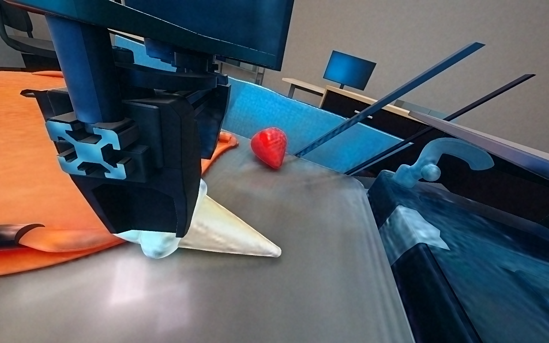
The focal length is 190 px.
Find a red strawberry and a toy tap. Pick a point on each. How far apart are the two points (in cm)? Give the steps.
Red strawberry: at (272, 150), depth ~ 19.4 cm
Toy tap: at (425, 161), depth ~ 16.7 cm
Gap in the image plane ~ 13.8 cm
Depth gap = 19.4 - 16.7 = 2.7 cm
Straight-line distance = sqrt(gap in the image plane**2 + depth gap**2) = sqrt(13.8**2 + 2.7**2) = 14.1 cm
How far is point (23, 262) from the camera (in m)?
0.07
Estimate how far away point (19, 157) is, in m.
0.12
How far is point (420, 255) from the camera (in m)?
0.12
